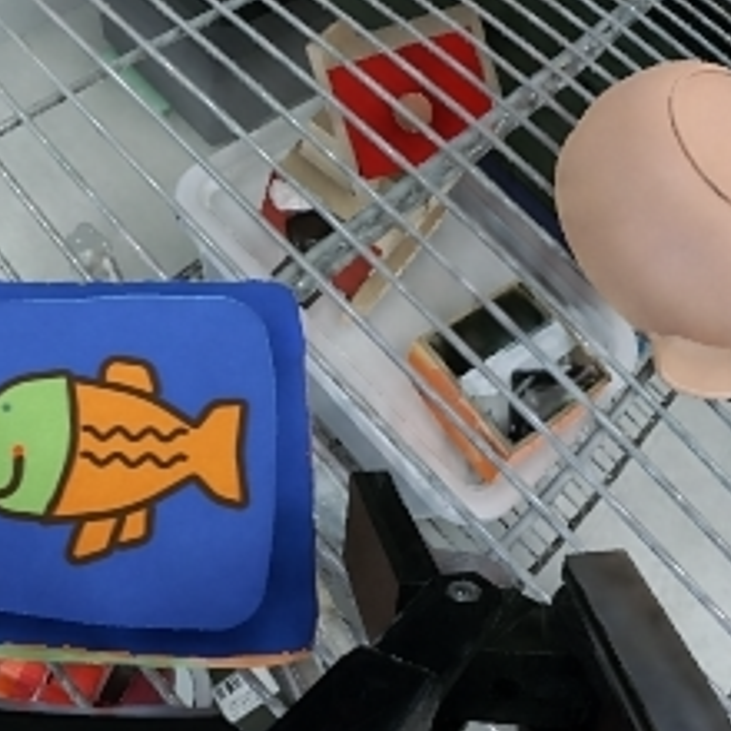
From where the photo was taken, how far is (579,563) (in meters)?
0.112

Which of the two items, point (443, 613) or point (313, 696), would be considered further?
point (443, 613)

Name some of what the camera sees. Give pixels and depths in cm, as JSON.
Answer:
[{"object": "peach bowl", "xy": [702, 214], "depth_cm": 24.7}, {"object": "soft cube", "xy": [107, 443], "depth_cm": 14.1}]

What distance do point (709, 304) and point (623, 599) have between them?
0.183m

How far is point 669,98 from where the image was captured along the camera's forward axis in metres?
0.260

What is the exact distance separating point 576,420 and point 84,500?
2.143 feet

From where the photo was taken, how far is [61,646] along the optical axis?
129 millimetres

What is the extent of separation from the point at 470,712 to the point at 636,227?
0.192 metres

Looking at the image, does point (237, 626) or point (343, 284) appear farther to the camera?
point (343, 284)

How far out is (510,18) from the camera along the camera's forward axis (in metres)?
0.824

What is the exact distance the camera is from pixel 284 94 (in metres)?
1.154

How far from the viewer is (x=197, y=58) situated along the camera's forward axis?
954 millimetres

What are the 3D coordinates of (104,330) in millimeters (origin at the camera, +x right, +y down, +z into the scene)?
(-51, -6, 149)

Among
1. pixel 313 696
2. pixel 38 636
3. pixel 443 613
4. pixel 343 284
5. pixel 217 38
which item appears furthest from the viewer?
pixel 217 38

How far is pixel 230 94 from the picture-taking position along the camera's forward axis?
1.026 meters

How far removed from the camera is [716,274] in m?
0.252

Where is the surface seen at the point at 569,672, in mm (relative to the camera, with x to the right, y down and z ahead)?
(31, 45, 108)

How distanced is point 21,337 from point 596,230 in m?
0.202
